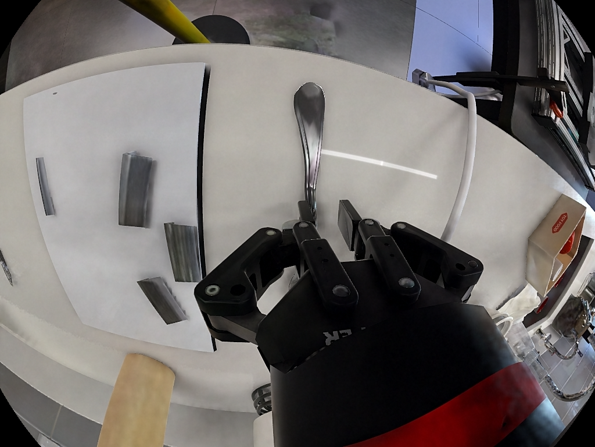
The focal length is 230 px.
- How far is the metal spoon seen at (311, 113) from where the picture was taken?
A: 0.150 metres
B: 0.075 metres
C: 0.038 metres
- A
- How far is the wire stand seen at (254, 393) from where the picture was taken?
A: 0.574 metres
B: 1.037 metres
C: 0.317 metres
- C
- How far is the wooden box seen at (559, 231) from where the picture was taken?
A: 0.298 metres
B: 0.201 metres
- B
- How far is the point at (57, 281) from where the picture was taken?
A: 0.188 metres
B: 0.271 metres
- A
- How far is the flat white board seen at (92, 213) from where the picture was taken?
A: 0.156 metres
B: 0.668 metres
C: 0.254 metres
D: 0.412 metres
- A
